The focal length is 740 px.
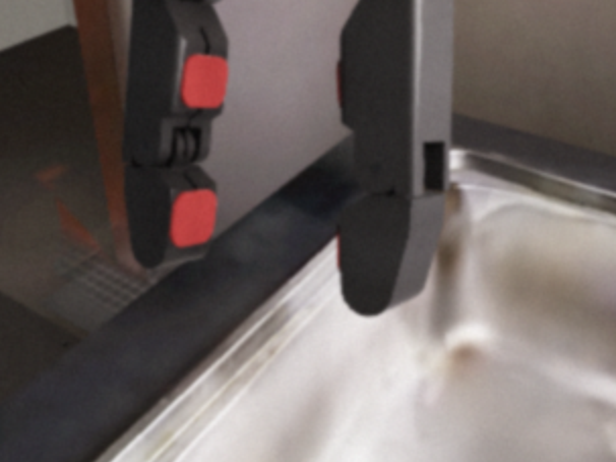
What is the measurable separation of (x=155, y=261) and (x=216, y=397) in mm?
138

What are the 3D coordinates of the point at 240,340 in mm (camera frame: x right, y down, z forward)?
(-46, 75, 512)

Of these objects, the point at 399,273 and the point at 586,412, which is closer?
the point at 399,273

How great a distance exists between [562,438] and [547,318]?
114 mm

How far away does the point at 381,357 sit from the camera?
67.2 centimetres

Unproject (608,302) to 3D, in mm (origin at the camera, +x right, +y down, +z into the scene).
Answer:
(272, 64, 687)

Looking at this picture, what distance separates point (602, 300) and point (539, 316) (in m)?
0.065

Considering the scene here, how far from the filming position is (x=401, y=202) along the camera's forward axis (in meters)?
0.314

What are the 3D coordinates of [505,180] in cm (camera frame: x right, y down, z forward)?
(18.6, -4.8, 70.8)

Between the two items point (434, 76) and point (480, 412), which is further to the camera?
point (480, 412)

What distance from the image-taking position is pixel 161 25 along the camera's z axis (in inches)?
14.53

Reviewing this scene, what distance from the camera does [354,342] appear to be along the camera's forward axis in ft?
2.043

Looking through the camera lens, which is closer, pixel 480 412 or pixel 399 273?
pixel 399 273

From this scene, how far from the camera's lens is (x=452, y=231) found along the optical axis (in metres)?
0.721

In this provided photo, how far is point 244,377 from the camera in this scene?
50.6 cm

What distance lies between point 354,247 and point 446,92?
3.13 inches

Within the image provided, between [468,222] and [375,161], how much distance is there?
1.388 ft

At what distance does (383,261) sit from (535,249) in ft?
1.403

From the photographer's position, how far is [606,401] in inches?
27.71

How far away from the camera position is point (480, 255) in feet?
2.402

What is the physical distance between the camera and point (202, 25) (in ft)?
1.260
